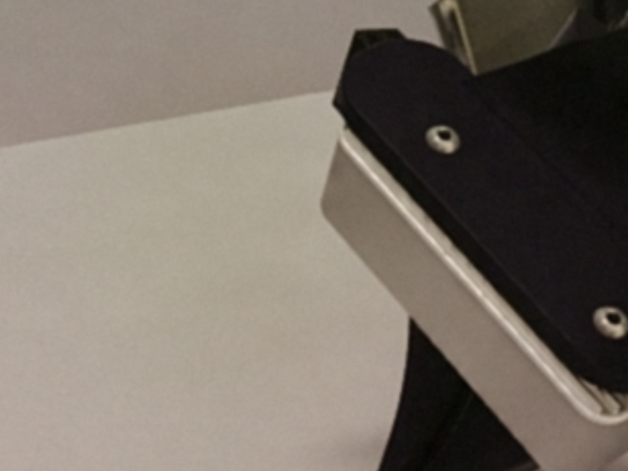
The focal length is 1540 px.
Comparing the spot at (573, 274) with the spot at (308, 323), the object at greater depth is the spot at (308, 323).
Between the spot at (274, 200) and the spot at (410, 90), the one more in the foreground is the spot at (410, 90).
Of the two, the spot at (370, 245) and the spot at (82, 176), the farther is the spot at (82, 176).
